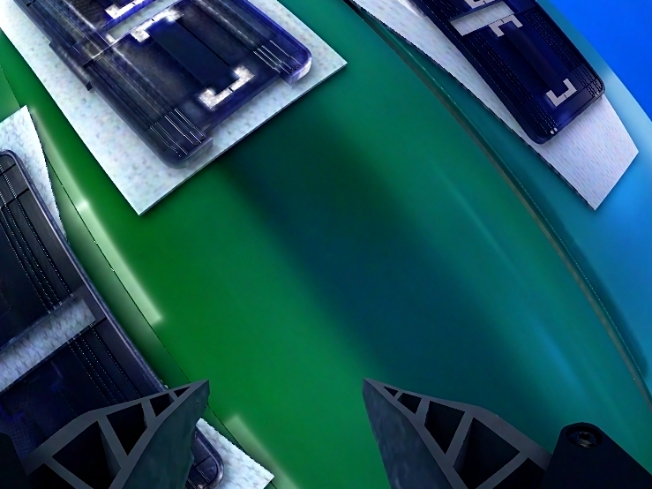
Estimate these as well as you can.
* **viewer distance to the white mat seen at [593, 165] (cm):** 40
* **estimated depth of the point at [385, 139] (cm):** 36
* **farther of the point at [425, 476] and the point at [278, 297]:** point at [278, 297]
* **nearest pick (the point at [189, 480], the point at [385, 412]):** point at [385, 412]
